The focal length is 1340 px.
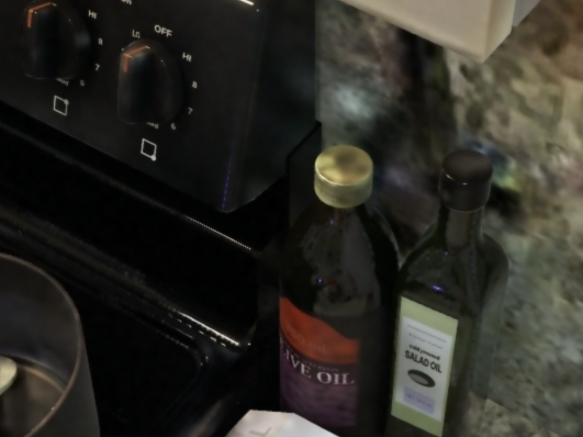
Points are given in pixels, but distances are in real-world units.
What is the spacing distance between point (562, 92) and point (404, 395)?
249mm

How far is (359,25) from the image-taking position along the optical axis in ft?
2.73

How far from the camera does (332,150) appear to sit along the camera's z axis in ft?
2.67

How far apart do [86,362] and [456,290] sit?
0.23 meters

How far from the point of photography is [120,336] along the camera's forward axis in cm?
96.8

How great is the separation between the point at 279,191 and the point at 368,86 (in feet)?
0.31

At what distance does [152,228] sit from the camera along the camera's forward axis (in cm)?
95.1

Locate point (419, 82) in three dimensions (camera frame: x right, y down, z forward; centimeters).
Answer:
(8.0, -8.4, 83.4)

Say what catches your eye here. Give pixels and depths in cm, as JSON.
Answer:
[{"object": "dark bottle", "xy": [443, 360], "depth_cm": 86.2}, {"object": "stove knob", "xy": [54, 49], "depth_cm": 84.2}]

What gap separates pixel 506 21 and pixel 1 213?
730 millimetres

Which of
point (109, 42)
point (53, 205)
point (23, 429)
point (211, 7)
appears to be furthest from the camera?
point (53, 205)

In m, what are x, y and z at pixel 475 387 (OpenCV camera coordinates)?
(0.123, 0.113, 0.899)

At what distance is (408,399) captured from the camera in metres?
0.91

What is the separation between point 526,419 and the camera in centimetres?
98.5

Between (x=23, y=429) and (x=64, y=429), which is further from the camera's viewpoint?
(x=23, y=429)

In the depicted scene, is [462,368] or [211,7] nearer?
[211,7]

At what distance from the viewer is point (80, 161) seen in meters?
0.96

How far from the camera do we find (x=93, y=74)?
85.3 centimetres
